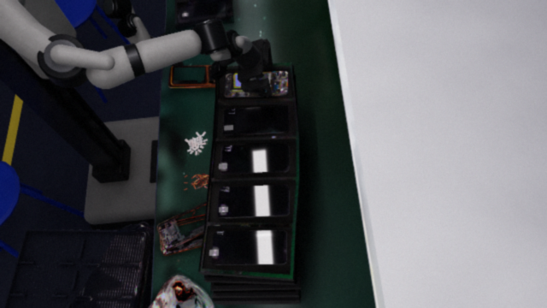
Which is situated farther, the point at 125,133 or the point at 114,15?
the point at 125,133

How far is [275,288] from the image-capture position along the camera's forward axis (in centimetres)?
104.2

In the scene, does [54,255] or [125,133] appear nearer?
[54,255]

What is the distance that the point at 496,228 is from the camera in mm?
720

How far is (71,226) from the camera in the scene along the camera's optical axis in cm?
216.1

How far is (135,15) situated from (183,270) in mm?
735

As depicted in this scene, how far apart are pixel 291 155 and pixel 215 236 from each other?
0.844 feet

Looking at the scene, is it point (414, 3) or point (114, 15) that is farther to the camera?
point (114, 15)

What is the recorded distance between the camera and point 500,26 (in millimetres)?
879

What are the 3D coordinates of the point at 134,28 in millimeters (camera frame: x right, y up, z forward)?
(-399, 360, 1367)

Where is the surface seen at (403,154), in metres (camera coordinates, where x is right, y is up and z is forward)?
(0.215, -0.001, 0.786)

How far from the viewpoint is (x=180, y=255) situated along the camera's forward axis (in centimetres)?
127.3

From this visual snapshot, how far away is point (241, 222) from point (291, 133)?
255 millimetres

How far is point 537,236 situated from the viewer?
2.327ft

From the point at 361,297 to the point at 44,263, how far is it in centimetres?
88.0

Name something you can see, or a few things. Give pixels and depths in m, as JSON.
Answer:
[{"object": "black tray", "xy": [272, 274], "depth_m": 0.988}, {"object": "dark phone", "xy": [233, 203], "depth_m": 1.076}]

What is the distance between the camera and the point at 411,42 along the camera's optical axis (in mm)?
882

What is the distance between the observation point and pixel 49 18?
1235mm
